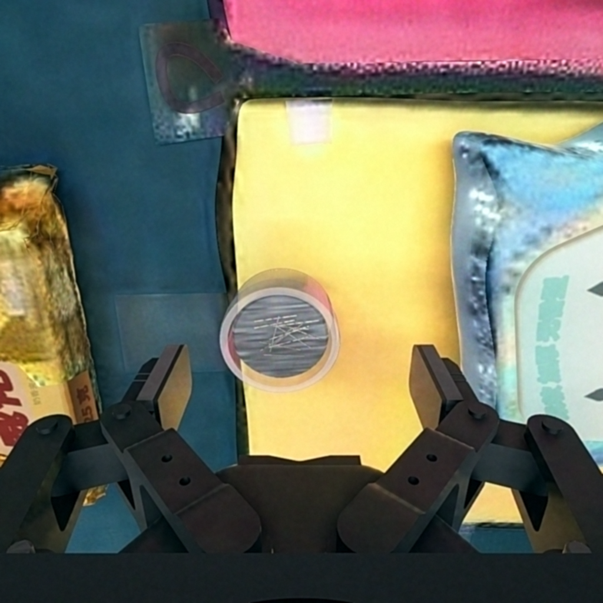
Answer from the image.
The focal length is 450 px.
What's the z-distance of the point at (388,360) from the camera (centimeters)? Tell me briefly.
Answer:
Depth: 28.0 centimetres.
How much is the distance from the point at (496,91) to the point at (388,360) (centimeters)? Tell me briefly.
Answer:
~15.8 centimetres
Check whether the distance from the camera to the point at (248,229) exceeds 20 centimetres.
Answer:
yes
